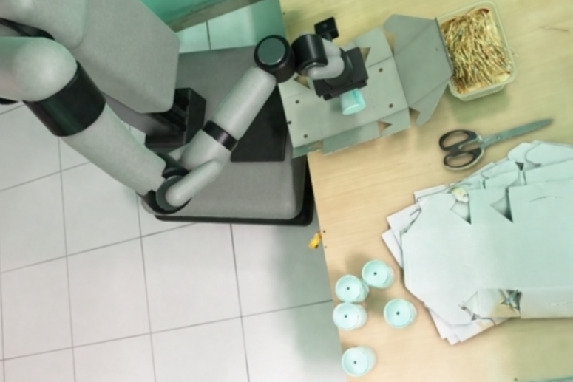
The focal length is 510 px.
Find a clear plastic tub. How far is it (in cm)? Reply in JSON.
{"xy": [481, 91], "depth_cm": 95.2}
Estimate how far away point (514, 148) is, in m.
0.982
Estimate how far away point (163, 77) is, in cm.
98.8
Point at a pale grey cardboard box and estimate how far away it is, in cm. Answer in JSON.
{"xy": [337, 134], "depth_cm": 111.3}
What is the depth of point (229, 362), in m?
1.459
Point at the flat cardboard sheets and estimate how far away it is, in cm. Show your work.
Pixel: (548, 244)
Opposite edges: (514, 186), (528, 318)
Span in pixels = √((528 − 514)² + (318 − 186)²) = 133 px
Actual span ≈ 24.4 cm
Depth = focal length × actual span / span in pixels = 510 × 24.4 / 133 = 93.6 cm
